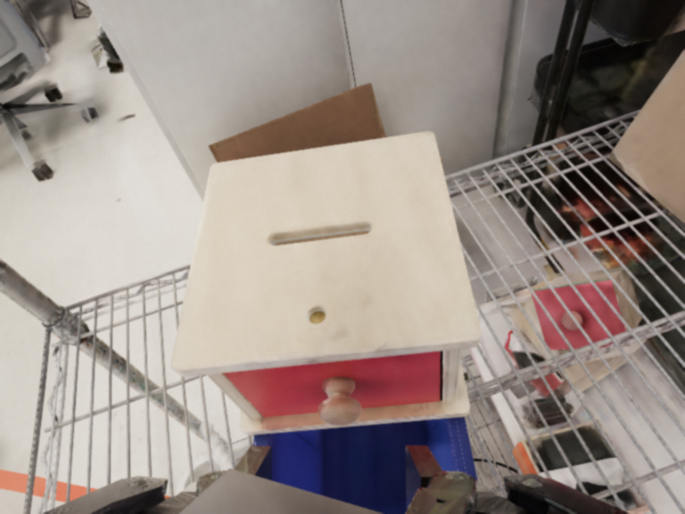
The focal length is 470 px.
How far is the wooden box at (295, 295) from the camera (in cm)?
24.2
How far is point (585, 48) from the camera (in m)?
1.143
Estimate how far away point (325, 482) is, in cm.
41.1
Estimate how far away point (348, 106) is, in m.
1.198
